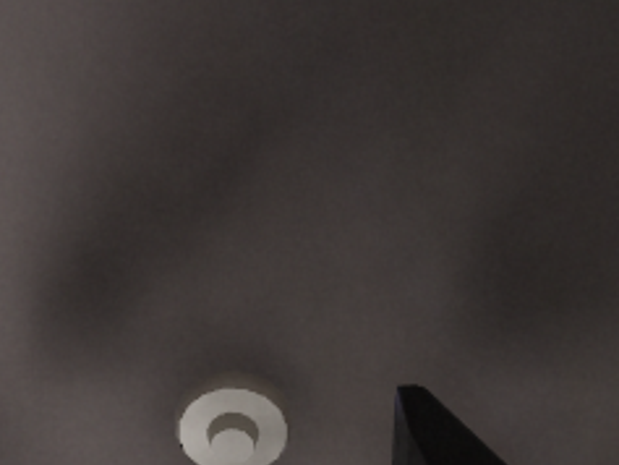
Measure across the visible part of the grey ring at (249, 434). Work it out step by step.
Physical size ≈ 1.3 cm
Edge pixels: (175, 423), (291, 423)
Size in the image = 291 - 175 = 116 px
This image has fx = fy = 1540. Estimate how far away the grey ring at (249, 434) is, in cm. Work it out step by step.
Depth = focal length × physical size / size in the image = 1540 × 1.3 / 116 = 17.3 cm
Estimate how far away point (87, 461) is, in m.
0.181
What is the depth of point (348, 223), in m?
0.165
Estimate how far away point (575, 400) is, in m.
0.177
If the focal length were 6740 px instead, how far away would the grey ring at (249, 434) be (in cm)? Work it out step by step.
Depth = focal length × physical size / size in the image = 6740 × 1.3 / 116 = 75.5 cm
